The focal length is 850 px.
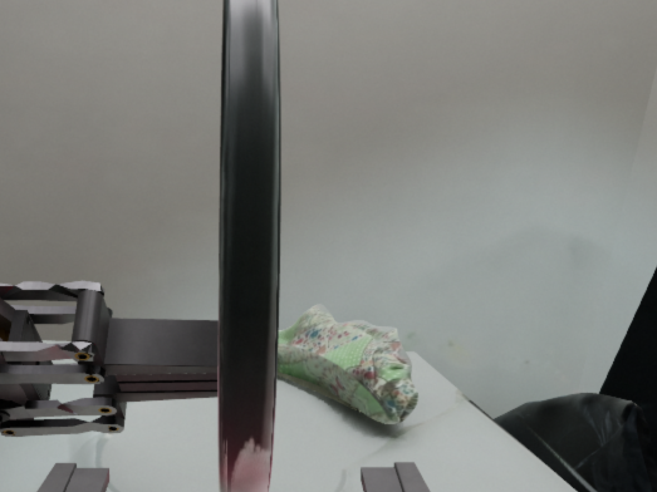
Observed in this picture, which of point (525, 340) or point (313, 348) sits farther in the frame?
point (525, 340)

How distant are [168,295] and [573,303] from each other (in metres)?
0.78

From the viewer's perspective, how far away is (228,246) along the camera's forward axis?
0.675ft

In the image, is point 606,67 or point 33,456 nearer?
point 33,456

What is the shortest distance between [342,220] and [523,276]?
38.4 cm

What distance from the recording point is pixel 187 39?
1.27 metres

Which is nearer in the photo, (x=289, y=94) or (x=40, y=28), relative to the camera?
(x=40, y=28)

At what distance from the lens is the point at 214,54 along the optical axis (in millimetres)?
1289

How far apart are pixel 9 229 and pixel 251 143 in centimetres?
113.9

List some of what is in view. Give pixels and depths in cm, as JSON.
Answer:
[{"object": "round lid", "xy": [243, 153], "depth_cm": 20.8}, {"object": "floral patchwork cloth", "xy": [346, 372], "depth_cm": 83.2}]

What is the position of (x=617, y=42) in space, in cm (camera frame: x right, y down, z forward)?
(50.6, -36.0, 154.0)

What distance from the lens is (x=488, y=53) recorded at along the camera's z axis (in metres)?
1.46

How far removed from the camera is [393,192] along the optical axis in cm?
146.4

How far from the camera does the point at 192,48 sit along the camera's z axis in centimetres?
127.5

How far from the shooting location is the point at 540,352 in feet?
5.47

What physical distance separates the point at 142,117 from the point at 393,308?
1.836ft

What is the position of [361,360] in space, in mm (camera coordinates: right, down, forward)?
(30, 109, 819)

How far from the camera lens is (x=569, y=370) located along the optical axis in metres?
1.71
